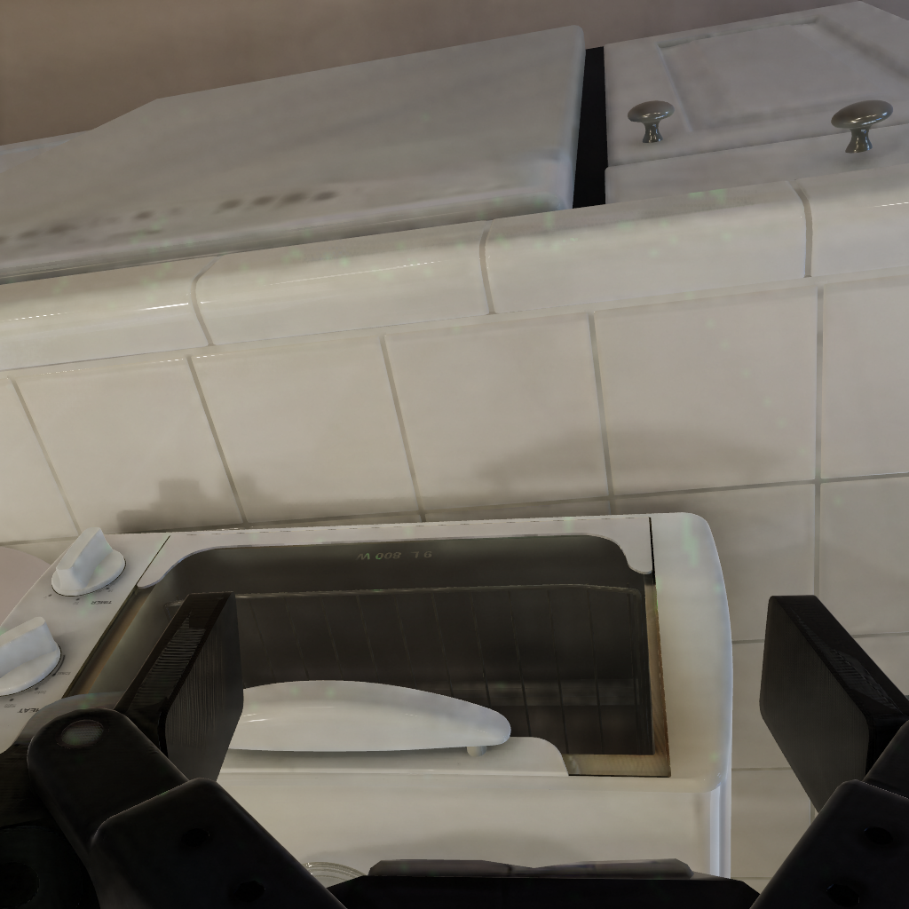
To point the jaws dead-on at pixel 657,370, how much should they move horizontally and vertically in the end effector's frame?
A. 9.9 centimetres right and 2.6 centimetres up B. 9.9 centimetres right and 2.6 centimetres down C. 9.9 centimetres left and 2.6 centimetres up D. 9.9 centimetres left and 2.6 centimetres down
B
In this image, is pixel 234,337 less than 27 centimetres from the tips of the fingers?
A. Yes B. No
B
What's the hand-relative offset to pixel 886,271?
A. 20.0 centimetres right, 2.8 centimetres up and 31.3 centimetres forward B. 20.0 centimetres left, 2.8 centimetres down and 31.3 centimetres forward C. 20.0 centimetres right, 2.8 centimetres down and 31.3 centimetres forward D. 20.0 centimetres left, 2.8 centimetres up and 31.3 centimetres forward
A
